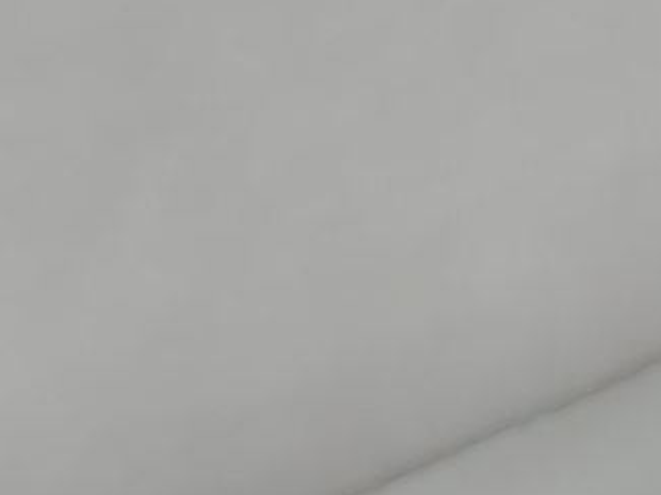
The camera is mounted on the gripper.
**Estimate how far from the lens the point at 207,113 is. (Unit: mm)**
464 mm

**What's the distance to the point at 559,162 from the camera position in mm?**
515 mm

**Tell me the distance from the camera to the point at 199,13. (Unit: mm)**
455 mm

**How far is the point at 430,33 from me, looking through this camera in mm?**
485 mm

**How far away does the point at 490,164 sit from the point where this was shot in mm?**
505 mm

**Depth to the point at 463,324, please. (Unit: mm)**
515 mm

